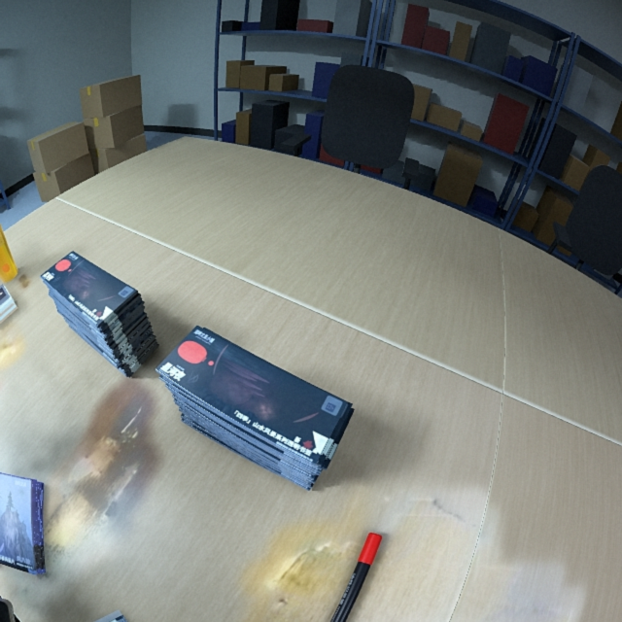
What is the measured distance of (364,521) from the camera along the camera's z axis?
321 millimetres

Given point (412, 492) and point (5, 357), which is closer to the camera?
point (412, 492)

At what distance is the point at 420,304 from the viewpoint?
23.62 inches

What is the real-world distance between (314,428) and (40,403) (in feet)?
1.448

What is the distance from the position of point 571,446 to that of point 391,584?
41.0 centimetres

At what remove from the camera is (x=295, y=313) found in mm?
547

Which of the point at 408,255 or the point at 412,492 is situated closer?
the point at 412,492

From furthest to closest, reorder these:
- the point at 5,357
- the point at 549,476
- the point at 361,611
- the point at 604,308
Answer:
the point at 604,308, the point at 5,357, the point at 549,476, the point at 361,611

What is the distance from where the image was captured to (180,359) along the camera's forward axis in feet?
1.027

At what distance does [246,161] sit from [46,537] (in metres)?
1.165

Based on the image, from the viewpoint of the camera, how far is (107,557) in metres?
0.237

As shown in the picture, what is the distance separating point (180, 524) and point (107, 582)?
134 millimetres

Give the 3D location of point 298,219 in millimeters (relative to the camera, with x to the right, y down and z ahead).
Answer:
(-31, -233, 770)

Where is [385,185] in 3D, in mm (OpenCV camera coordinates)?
(257, -436, 1005)

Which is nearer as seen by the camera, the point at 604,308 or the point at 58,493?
the point at 58,493

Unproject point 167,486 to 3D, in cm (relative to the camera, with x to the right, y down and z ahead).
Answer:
(-17.9, 22.0, 32.1)

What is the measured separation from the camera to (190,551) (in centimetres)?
27.0

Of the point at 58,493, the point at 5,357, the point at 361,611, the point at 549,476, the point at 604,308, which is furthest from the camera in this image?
the point at 604,308

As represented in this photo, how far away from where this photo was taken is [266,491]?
33.8 cm

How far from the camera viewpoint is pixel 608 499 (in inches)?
12.24

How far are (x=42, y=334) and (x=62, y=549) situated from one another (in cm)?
38.6

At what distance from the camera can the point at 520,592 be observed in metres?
0.234

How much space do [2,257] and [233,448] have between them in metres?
0.695
